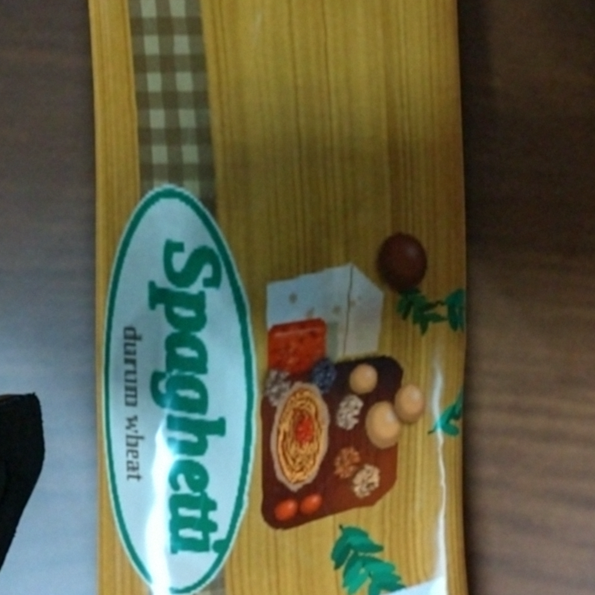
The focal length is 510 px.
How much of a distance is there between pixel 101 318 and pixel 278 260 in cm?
4.0

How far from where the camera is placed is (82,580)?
0.430ft

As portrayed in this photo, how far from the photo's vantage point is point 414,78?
0.099m

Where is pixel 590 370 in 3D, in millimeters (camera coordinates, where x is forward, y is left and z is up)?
(139, -80, -20)

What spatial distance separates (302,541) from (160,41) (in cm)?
10.3

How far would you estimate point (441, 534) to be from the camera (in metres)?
0.108

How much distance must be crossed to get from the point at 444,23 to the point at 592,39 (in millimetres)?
64

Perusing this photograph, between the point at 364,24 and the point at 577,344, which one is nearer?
the point at 364,24

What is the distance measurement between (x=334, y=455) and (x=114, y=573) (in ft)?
0.166

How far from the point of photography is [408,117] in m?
0.099

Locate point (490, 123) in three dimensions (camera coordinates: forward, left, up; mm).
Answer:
(136, -51, 47)

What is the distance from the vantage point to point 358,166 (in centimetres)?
9.8

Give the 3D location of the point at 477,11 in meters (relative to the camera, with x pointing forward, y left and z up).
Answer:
(0.135, -0.048, 0.076)

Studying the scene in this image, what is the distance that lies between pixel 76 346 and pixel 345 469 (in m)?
0.075

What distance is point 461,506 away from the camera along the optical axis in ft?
0.366

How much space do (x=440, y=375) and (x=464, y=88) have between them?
7.9cm

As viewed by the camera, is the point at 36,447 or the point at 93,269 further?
the point at 93,269

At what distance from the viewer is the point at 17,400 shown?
0.258 feet

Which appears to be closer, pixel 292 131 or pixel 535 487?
pixel 292 131

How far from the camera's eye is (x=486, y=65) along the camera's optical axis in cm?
13.5

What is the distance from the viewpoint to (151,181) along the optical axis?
0.100 meters
